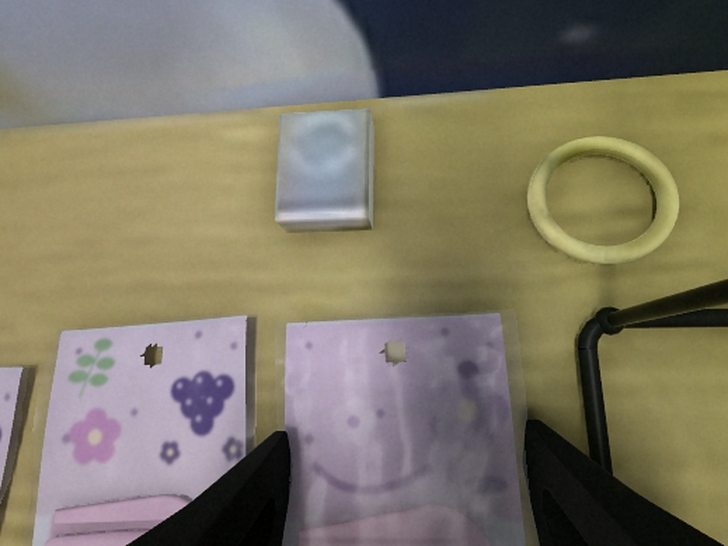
> In this wrist-cam shot, is the pale yellow ring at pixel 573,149 on the left or the right side of the fingers?
A) left
B) right
B
> Which way is the small silver block from the fingertips, left or right, and how far?
A) 2.2 centimetres right
B) 2.2 centimetres left
B
> Are the gripper and point 704,313 aligned to within 5 centimetres?
A) Yes
B) No
B
> left/right + up/down from the tool axis to point 610,323
A) 5.0 centimetres right, then 2.8 centimetres up
B) 5.0 centimetres right, then 2.8 centimetres down
C) 5.0 centimetres left, then 2.8 centimetres up
D) 5.0 centimetres left, then 2.8 centimetres down
A
